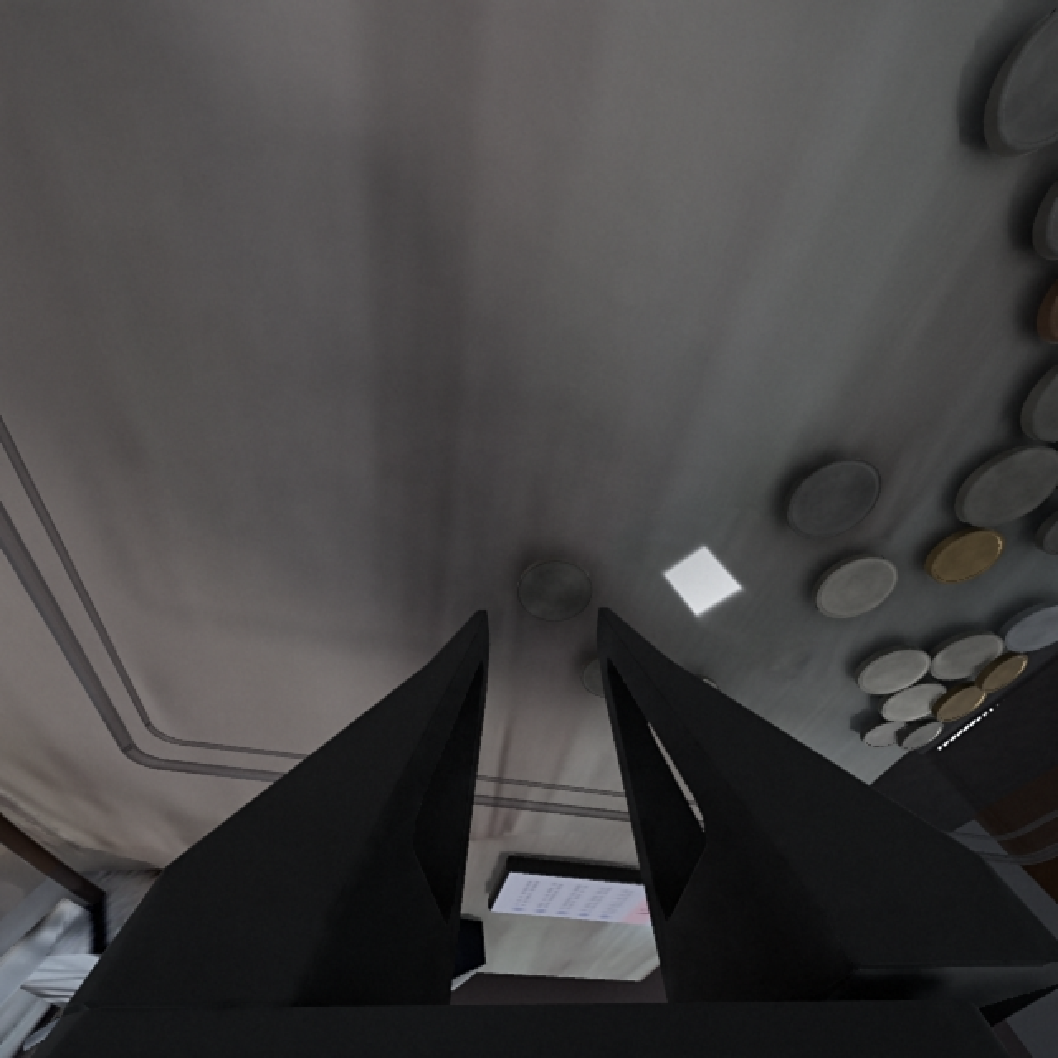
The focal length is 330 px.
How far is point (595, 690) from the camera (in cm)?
13.0
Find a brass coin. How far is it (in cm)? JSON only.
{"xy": [943, 562], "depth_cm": 10.3}
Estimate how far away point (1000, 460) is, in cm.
8.8
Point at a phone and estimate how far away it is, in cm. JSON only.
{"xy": [592, 881], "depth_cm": 20.8}
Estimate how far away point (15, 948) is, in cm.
17.7
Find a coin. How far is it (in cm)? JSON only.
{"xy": [881, 675], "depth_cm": 12.6}
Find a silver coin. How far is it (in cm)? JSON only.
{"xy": [543, 597], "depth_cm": 10.9}
